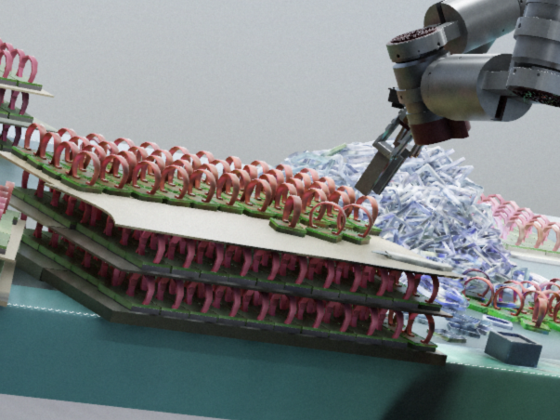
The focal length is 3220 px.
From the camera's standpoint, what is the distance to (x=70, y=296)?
405.3cm

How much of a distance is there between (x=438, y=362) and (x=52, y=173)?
1.871 feet

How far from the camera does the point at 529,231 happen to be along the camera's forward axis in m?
5.605

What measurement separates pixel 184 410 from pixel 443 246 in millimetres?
1021

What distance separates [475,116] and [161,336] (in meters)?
0.501

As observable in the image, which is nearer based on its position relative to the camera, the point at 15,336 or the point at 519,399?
the point at 15,336

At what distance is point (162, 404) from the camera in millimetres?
4076

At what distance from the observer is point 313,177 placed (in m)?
4.509

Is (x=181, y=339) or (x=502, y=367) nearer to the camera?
(x=181, y=339)

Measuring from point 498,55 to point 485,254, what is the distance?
1.125 m

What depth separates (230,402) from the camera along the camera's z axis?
4132 millimetres

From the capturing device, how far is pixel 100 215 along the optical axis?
4.205m

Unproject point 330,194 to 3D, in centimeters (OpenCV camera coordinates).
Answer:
(7.0, -2.1, 446.4)

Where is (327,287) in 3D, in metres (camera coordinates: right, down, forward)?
(0.061, 0.100, 4.152)

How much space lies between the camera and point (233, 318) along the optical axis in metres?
4.076

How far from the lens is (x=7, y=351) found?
3934mm

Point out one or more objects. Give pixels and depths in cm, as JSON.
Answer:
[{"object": "grey square block", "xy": [524, 350], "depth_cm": 441.3}, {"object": "green square block", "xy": [332, 236], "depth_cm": 424.6}]

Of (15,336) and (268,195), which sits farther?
(268,195)
